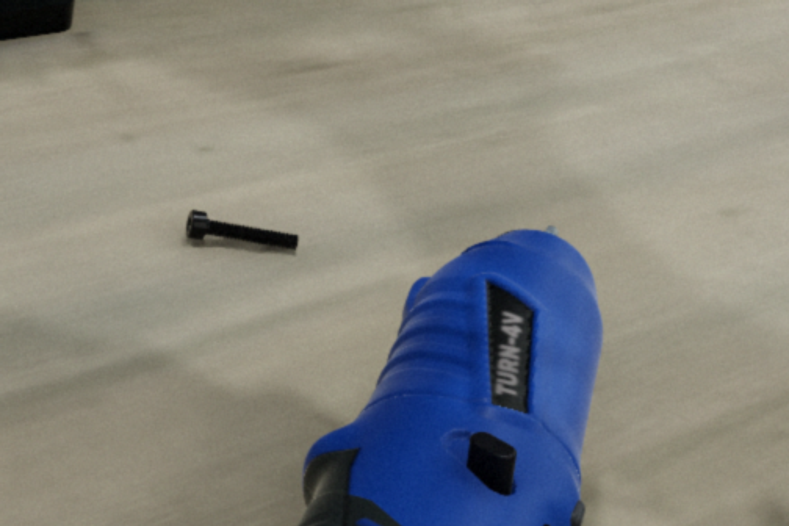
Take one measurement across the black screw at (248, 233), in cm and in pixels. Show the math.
Physical span ≈ 3.0 cm
Edges: (186, 223), (298, 242)
Span in the image = √((298 − 186)² + (242 − 223)²) = 114 px
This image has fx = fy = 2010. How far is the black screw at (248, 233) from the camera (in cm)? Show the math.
Distance = focal length × physical span / span in the image = 2010 × 3.0 / 114 = 52.9 cm
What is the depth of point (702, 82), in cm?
71.8
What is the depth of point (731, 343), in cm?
55.9
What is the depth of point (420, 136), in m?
0.616
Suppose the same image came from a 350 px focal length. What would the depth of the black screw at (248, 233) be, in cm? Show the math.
Distance = focal length × physical span / span in the image = 350 × 3.0 / 114 = 9.2 cm
